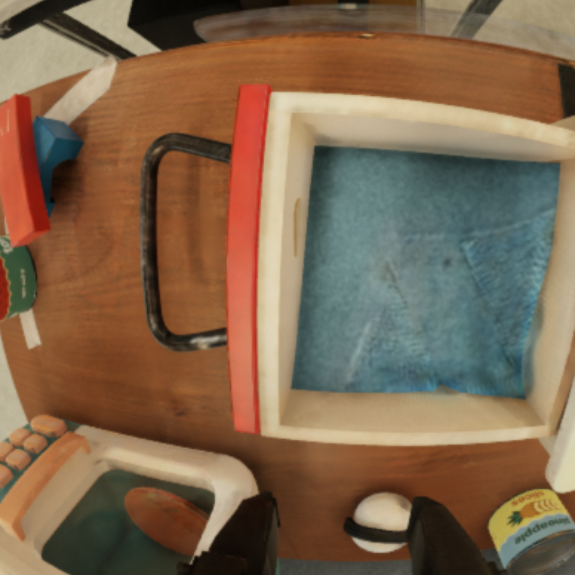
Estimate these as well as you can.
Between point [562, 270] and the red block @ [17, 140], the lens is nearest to point [562, 270].
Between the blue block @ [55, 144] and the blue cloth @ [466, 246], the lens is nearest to the blue cloth.
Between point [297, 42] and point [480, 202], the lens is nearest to point [480, 202].
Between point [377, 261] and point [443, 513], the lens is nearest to point [443, 513].
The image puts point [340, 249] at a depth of 149 mm.
